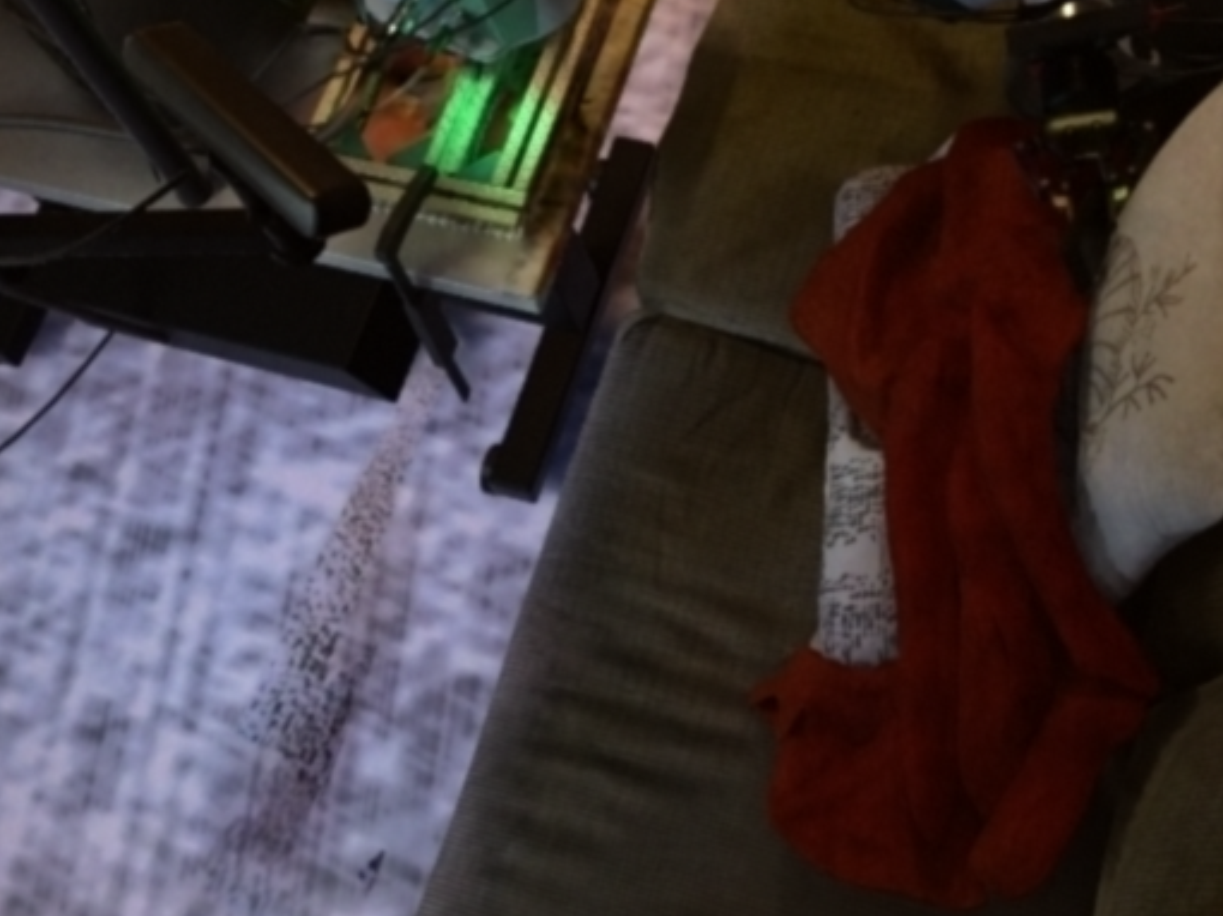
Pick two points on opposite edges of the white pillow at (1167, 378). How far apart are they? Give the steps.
Real size: about 42.7 cm
Opposite edges: (1142, 582), (1202, 100)
Size in the image = sqrt((1202 - 1142)^2 + (582 - 100)^2) = 486 px
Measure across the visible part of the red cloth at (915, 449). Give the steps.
Real size: about 68.2 cm
Opposite edges: (877, 201), (987, 904)
Size in the image = sqrt((987 - 877)^2 + (904 - 201)^2) = 712 px
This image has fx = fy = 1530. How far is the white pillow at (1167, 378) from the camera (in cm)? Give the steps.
Depth = focal length * real size / size in the image = 1530 * 42.7 / 486 = 134.4 cm
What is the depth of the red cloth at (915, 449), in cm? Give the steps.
Depth = focal length * real size / size in the image = 1530 * 68.2 / 712 = 146.6 cm
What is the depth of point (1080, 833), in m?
1.504
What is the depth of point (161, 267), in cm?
216.9
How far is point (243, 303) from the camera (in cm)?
213.1
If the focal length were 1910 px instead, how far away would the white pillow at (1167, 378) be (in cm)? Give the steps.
Depth = focal length * real size / size in the image = 1910 * 42.7 / 486 = 167.8 cm
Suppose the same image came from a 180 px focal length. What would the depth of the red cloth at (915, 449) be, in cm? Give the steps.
Depth = focal length * real size / size in the image = 180 * 68.2 / 712 = 17.2 cm
